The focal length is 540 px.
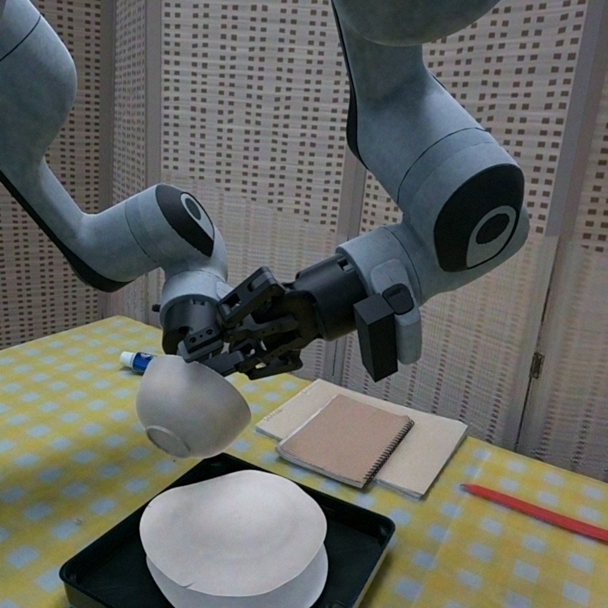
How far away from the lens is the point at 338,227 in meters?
1.263

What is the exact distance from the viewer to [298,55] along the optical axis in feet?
3.820

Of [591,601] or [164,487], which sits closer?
[591,601]

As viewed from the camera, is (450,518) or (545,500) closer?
(450,518)

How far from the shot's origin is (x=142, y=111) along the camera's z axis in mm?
1289

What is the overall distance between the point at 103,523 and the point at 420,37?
2.146ft

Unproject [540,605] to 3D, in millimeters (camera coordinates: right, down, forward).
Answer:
(267, 340, 612)

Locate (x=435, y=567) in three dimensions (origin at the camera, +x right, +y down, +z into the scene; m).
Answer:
(0.158, 0.318, 0.654)

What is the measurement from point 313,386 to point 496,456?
0.350 meters

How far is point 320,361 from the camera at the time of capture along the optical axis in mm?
1374

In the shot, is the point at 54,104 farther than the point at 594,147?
No

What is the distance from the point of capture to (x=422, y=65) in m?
0.453

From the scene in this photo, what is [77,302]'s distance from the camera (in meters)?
1.743

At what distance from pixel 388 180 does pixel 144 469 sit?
562mm

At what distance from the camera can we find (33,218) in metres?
0.636

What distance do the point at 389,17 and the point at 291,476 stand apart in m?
0.672

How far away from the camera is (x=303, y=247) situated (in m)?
1.291
